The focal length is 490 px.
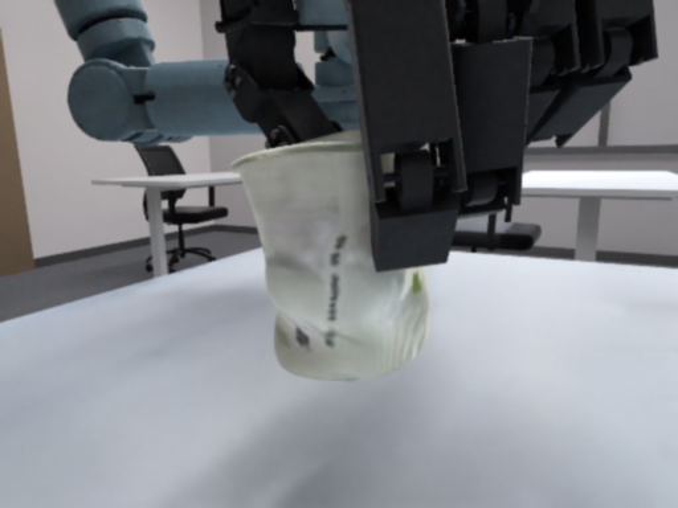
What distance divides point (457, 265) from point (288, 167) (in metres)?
0.461

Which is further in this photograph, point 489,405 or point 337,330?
point 489,405

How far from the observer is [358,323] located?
14.9 cm

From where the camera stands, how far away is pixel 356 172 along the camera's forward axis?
133 millimetres

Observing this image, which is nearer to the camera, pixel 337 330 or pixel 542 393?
pixel 337 330

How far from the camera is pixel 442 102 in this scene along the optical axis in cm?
10.9

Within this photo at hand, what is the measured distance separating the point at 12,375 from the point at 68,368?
0.100 ft

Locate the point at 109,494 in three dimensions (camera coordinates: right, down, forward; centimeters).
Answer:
(-9.0, 9.4, 19.1)

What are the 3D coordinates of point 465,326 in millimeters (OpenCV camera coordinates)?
(96, 55, 370)

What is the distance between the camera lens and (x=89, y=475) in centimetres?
20.3

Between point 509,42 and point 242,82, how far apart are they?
0.407ft

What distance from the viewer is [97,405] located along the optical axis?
0.852ft

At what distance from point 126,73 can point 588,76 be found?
1.342 feet

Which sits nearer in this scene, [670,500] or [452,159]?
[452,159]

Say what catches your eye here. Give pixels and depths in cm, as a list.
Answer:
- white cup [325,183]: 13.5 cm

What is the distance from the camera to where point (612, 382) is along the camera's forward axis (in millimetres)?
276

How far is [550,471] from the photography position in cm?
20.1

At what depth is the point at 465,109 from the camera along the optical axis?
0.130 m
